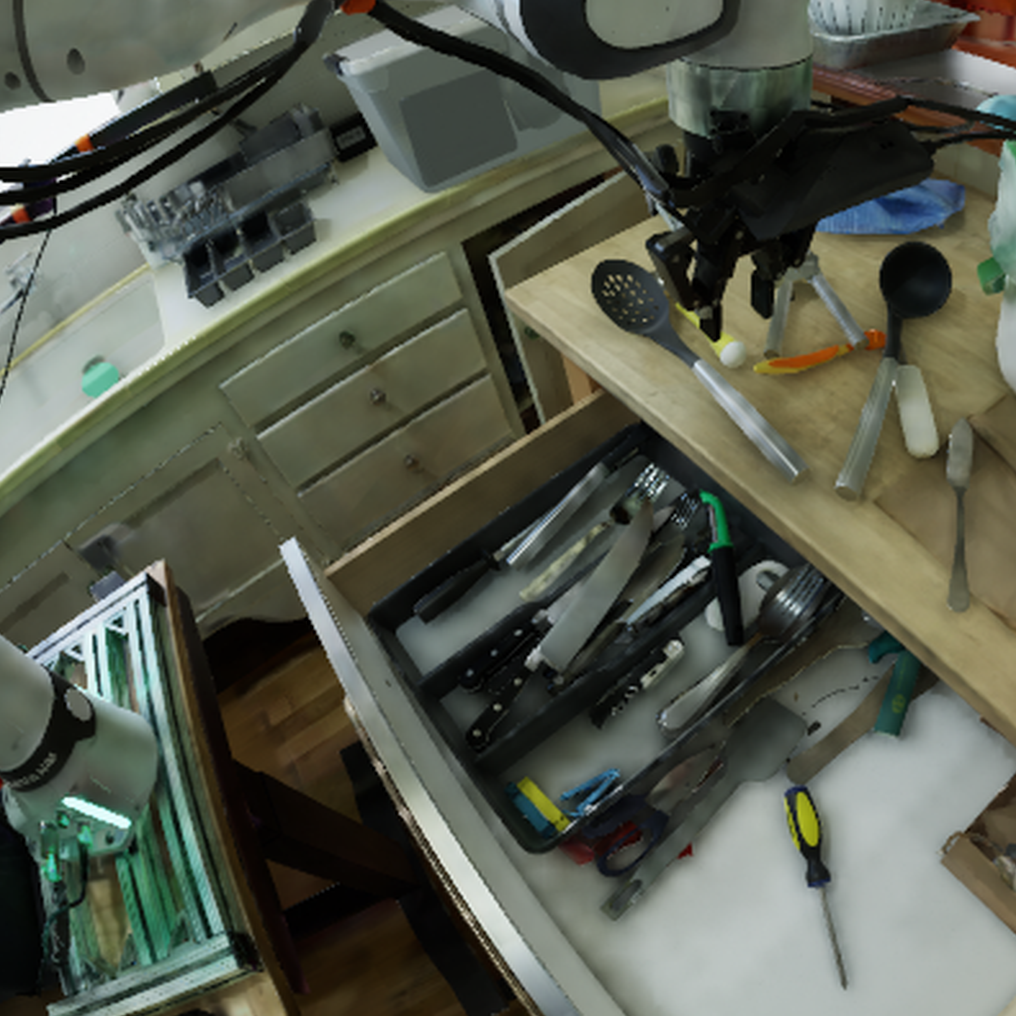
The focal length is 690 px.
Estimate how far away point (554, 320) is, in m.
0.769
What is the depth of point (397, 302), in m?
1.158
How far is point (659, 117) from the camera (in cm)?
124.7
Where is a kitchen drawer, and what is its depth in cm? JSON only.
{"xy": [471, 423], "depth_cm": 143.0}
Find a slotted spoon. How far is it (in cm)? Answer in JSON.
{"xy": [760, 425], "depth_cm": 58.4}
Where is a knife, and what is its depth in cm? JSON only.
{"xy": [477, 675], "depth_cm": 68.2}
